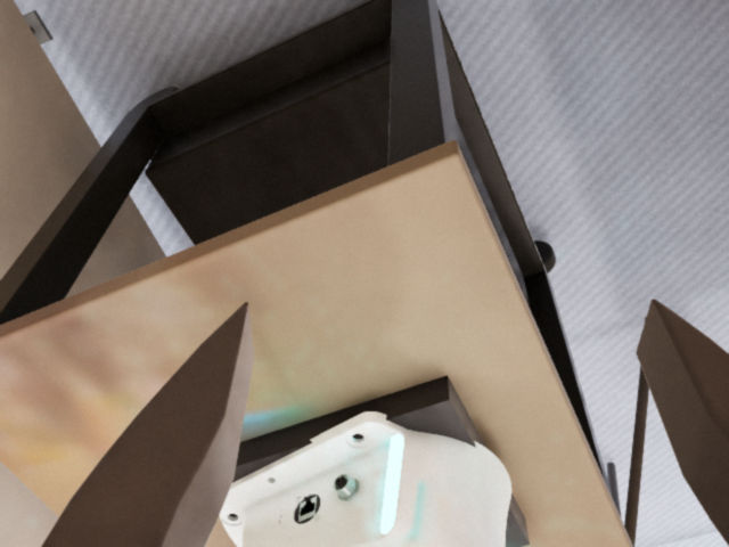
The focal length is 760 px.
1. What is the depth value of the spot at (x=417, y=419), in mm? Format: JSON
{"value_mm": 528}
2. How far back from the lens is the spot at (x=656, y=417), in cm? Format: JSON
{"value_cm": 134.0}
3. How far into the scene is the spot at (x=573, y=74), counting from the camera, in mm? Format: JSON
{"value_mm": 1000}
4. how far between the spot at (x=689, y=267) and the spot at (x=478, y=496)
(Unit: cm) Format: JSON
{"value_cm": 78.4}
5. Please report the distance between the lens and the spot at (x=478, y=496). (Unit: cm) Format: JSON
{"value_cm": 51.9}
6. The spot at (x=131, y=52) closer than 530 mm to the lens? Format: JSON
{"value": false}
